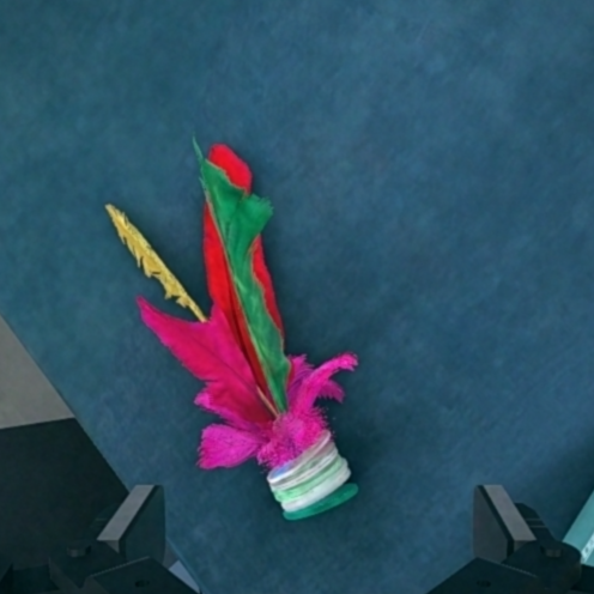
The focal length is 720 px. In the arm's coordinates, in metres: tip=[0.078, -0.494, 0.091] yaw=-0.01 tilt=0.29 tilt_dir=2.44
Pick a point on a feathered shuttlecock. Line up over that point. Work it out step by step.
Feathered shuttlecock: at (253, 349)
Spot straight below the gripper: (400, 438)
Error right in the picture ≈ -0.070 m
Error up in the picture ≈ 0.046 m
Picture right, in the arm's axes = (cos(yaw), sin(yaw)) = (cos(-0.01), sin(-0.01)) = (1.000, -0.010)
Picture up, in the arm's axes = (-sin(yaw), cos(yaw)) = (0.010, 1.000)
Move = error right · picture right + error up · picture up = -0.070 · (1.000, -0.010) + 0.046 · (0.010, 1.000) = (-0.070, 0.047) m
Target = tip + move = (0.078, -0.494) + (-0.070, 0.047) = (0.008, -0.447) m
Distance to move = √((-0.070)² + 0.047²) = 0.084 m
Lined up already (within 0.02 m)? 0.084 ≥ 0.02, so no
